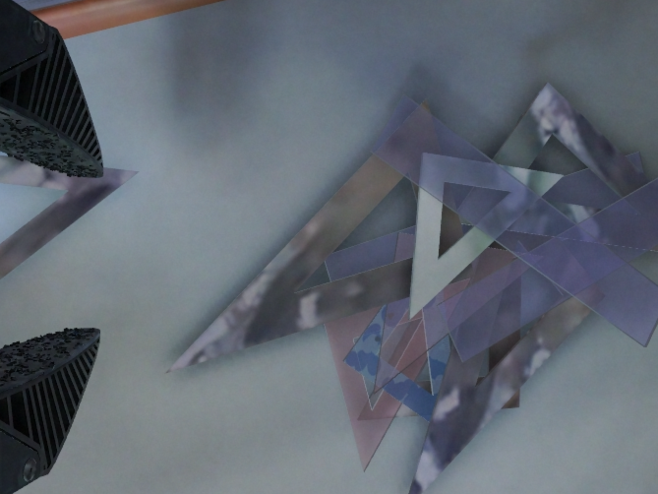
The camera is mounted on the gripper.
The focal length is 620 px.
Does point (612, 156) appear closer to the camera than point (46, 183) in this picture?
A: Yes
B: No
B
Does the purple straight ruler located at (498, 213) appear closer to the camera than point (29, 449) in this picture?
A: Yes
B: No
B
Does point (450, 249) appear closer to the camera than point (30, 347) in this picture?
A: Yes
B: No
B
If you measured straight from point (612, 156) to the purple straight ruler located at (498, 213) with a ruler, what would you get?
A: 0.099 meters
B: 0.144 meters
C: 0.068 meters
C
